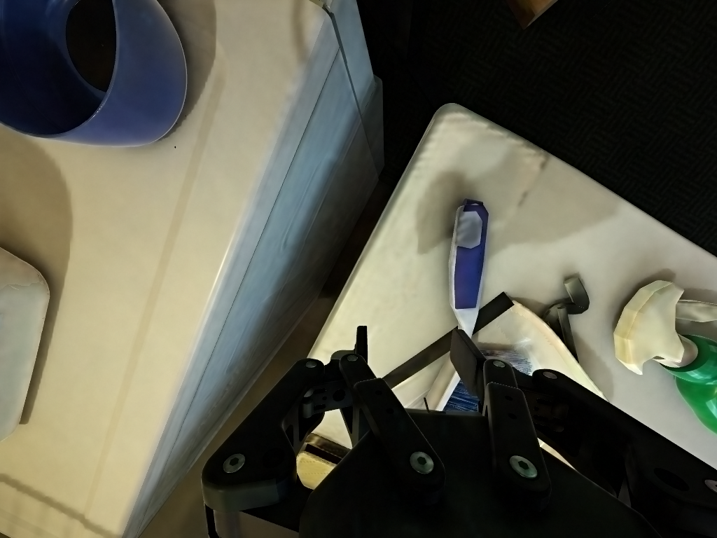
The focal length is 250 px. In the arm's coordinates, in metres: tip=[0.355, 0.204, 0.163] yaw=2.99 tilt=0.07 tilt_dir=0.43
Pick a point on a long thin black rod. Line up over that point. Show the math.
Long thin black rod: at (561, 308)
Going straight down, the gripper lands at: (399, 285)
Gap right in the image ≈ 0.159 m
Gap up in the image ≈ -0.011 m
Image right, in the arm's axes = (cos(yaw), sin(yaw)) = (cos(2.99), sin(2.99)) = (-0.989, 0.151)
Image up, in the arm's axes = (-sin(yaw), cos(yaw)) = (-0.151, -0.989)
Move = gap right · image right + gap up · image up = 0.159 · (-0.989, 0.151) + (-0.011) · (-0.151, -0.989) = (-0.156, 0.035) m
Target = tip + move = (0.355, 0.204) + (-0.156, 0.035) = (0.199, 0.239) m
Distance to move = √((-0.156)² + 0.035²) = 0.160 m
Lined up before moving (within 0.02 m)? 0.160 ≥ 0.02, so no
